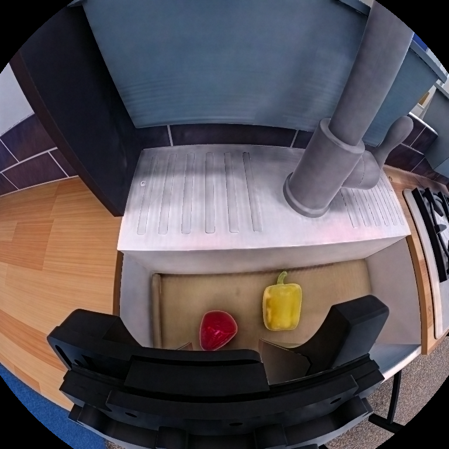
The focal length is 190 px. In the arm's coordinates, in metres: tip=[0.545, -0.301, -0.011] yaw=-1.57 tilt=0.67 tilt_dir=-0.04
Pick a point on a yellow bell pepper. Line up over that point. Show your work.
Yellow bell pepper: pixel (289, 308)
Where the gripper would land: (223, 338)
Gap right in the image ≈ 0.066 m
Gap up in the image ≈ 0.026 m
Image right, in the arm's axes = (cos(yaw), sin(yaw)) = (cos(-1.57), sin(-1.57)) = (0.001, -1.000)
Image up, in the arm's axes = (-sin(yaw), cos(yaw)) = (1.000, 0.001)
Move = gap right * image right + gap up * image up = 0.066 * (0.001, -1.000) + 0.026 * (1.000, 0.001) = (0.026, -0.066) m
Goal = tip + move = (0.545, -0.301) + (0.026, -0.066) = (0.571, -0.367) m
Distance to move = sqrt(0.026^2 + (-0.066)^2) = 0.071 m
Lined up already (within 0.02 m)? 0.071 >= 0.02, so no
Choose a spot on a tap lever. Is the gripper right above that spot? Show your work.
Tap lever: pixel (371, 160)
Where the gripper would land: (223, 338)
Gap right in the image ≈ 0.117 m
Gap up in the image ≈ 0.121 m
Image right, in the arm's axes = (cos(yaw), sin(yaw)) = (cos(-1.57), sin(-1.57)) = (0.001, -1.000)
Image up, in the arm's axes = (-sin(yaw), cos(yaw)) = (1.000, 0.001)
Move = gap right * image right + gap up * image up = 0.117 * (0.001, -1.000) + 0.121 * (1.000, 0.001) = (0.121, -0.117) m
Goal = tip + move = (0.545, -0.301) + (0.121, -0.117) = (0.666, -0.418) m
Distance to move = sqrt(0.121^2 + (-0.117)^2) = 0.168 m
Lined up (within 0.02 m)? 0.168 >= 0.02, so no
